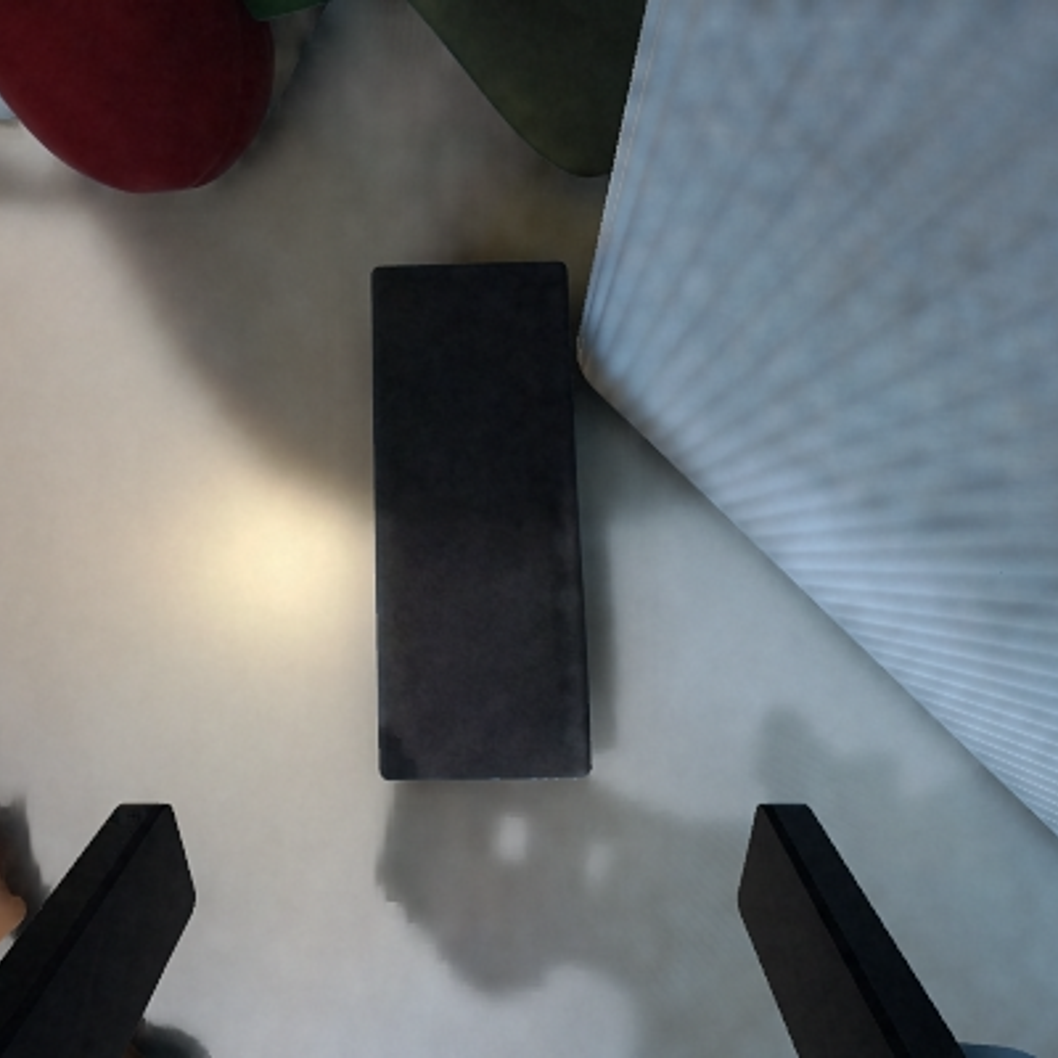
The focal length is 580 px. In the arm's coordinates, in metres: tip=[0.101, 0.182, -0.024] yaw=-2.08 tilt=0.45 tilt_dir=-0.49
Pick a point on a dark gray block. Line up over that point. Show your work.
Dark gray block: at (482, 395)
Where the gripper would land: (476, 730)
Offset right in the picture ~ 0.002 m
Offset up in the picture ~ 0.079 m
Picture right, in the arm's axes = (cos(yaw), sin(yaw)) = (cos(-2.08), sin(-2.08)) = (-0.487, -0.873)
Picture up, in the arm's axes = (-sin(yaw), cos(yaw)) = (0.873, -0.487)
Move = offset right * picture right + offset up * picture up = 0.002 * (-0.487, -0.873) + 0.079 * (0.873, -0.487) = (0.068, -0.040) m
Goal = tip + move = (0.101, 0.182) + (0.068, -0.040) = (0.169, 0.142) m
Length of the move = sqrt(0.068**2 + (-0.040)**2) = 0.079 m
Lined up to begin with (within 0.02 m)? 0.079 >= 0.02, so no
